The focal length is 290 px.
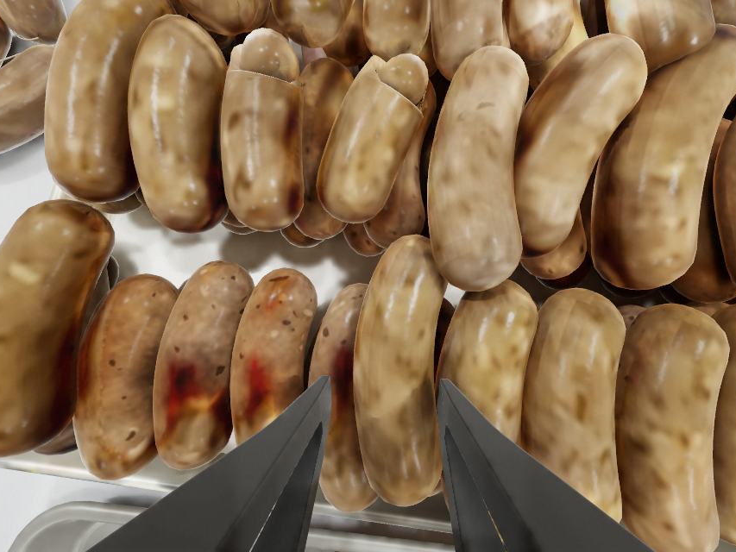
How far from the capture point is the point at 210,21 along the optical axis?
0.421 ft

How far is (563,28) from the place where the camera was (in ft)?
0.43

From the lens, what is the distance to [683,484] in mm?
95

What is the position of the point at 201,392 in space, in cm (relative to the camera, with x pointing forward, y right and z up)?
(14.1, -7.5, -5.4)

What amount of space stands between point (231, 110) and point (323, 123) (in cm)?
4.2

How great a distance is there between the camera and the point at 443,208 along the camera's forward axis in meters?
0.10

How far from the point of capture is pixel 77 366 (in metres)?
0.14

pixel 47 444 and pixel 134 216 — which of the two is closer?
pixel 47 444

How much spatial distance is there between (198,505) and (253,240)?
16.9cm

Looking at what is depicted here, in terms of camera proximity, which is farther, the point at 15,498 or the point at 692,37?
the point at 15,498

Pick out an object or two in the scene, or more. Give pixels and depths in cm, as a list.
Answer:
- sausage (407, 320): 10.8 cm

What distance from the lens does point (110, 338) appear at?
0.14m

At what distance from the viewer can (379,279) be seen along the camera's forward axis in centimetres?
11.6

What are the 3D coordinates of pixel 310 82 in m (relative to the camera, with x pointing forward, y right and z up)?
(0.146, -0.027, 0.095)

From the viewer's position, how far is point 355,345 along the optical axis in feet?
0.38

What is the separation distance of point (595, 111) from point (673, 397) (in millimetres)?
107

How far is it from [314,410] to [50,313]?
4.74 inches

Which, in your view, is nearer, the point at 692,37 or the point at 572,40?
the point at 692,37
